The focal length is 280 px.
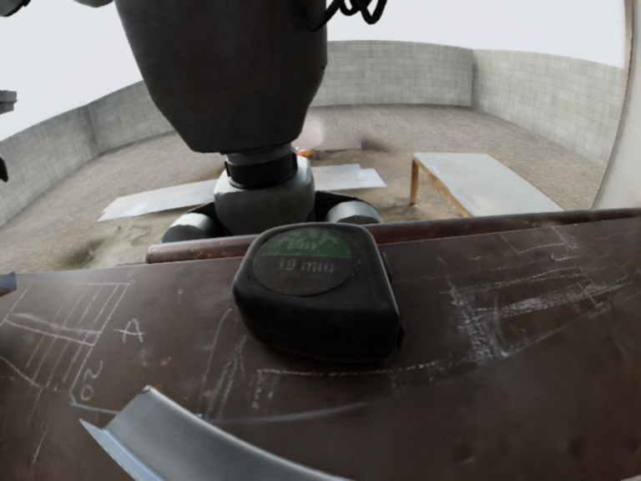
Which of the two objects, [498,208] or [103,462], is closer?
[103,462]

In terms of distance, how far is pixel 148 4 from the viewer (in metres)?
0.135

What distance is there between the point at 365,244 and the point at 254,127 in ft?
0.604

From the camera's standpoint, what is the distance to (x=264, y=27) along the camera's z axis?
0.565 ft

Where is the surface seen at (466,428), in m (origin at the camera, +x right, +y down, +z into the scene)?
(0.063, 0.081, 0.089)

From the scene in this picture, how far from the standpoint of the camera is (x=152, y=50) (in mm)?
174

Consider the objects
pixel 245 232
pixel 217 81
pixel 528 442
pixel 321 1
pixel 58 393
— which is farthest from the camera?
pixel 245 232

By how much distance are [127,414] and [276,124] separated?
0.259 meters

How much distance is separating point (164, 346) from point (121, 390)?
0.039m

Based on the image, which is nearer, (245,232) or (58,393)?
(58,393)

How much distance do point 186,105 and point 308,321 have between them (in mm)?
236

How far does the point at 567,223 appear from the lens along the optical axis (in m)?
0.210

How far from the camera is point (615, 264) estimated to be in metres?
0.146

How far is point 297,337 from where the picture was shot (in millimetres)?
117

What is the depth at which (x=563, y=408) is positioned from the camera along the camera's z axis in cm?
8.0

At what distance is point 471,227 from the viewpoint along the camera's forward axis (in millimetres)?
214

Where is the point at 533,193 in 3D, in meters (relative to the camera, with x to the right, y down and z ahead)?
(1.153, -0.255, 1.183)
